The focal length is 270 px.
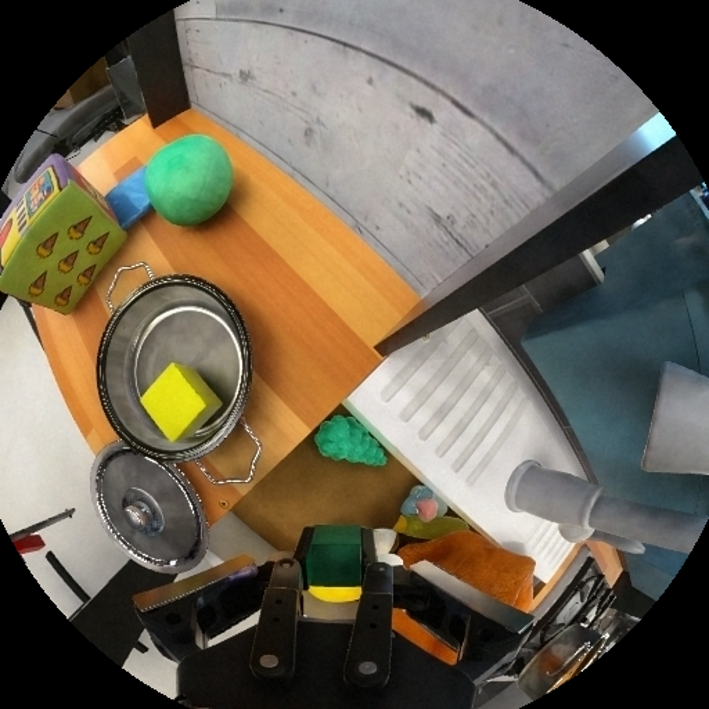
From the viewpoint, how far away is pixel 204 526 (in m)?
0.125

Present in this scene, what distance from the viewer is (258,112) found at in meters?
0.130

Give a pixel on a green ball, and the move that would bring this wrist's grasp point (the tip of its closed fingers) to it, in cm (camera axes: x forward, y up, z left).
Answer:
[201,166], offset (-2.2, 21.9, 7.8)

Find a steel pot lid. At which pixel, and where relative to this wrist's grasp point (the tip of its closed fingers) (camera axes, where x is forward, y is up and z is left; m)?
(154,510), offset (-0.014, 0.012, 0.119)

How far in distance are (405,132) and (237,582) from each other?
0.662ft

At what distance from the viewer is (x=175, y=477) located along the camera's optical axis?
128 millimetres

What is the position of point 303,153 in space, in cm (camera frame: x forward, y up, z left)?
(14.1, 13.3, 3.3)

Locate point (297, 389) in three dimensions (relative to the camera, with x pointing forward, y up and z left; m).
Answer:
(0.154, -0.021, 0.034)

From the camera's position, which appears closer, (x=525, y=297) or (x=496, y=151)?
(x=496, y=151)

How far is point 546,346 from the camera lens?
113 millimetres

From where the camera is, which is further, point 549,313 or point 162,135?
point 162,135

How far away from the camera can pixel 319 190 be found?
6.48 inches

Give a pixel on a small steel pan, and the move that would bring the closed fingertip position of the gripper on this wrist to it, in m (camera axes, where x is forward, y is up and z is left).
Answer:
[209,333], offset (0.014, 0.125, 0.078)

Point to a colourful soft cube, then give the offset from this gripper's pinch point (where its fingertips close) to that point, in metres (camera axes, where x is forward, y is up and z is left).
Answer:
(74, 258), offset (-0.033, 0.175, 0.177)

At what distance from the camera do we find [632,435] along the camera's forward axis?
0.085 m

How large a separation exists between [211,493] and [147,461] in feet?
0.156

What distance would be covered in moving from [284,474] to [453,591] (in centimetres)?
18.7

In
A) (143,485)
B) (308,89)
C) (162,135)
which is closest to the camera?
(308,89)

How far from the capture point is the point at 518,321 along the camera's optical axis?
0.161 metres

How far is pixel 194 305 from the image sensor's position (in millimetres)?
146

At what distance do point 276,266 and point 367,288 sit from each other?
0.201 ft

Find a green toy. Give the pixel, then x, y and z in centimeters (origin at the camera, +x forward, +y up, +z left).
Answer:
[342, 434], at (21.8, -6.6, 1.0)

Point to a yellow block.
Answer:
(193,405)
